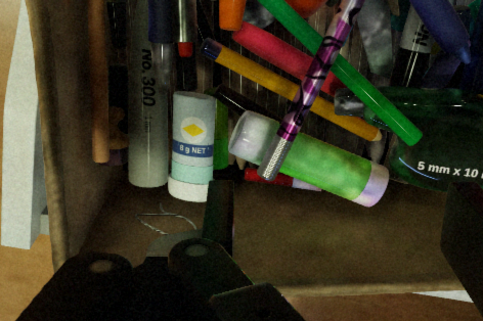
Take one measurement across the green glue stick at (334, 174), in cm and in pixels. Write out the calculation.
Real span ≈ 1.9 cm
Opposite edges: (328, 190), (344, 150)
Span in pixels = √((344 - 328)² + (190 - 150)²) = 43 px
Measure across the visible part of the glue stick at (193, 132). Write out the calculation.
Real span ≈ 5.0 cm
Opposite edges: (189, 201), (196, 93)
Span in pixels = √((196 - 189)² + (201 - 93)²) = 108 px
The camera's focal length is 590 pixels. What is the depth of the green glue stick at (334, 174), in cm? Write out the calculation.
Depth = focal length · real span / span in pixels = 590 · 1.9 / 43 = 26.1 cm
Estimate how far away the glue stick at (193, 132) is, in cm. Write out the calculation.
Depth = focal length · real span / span in pixels = 590 · 5.0 / 108 = 27.3 cm
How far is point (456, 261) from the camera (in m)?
0.16
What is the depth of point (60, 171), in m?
0.22
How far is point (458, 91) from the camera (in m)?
0.24
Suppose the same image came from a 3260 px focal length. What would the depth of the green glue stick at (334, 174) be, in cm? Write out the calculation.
Depth = focal length · real span / span in pixels = 3260 · 1.9 / 43 = 144.0 cm
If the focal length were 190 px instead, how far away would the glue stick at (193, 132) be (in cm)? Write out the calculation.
Depth = focal length · real span / span in pixels = 190 · 5.0 / 108 = 8.8 cm
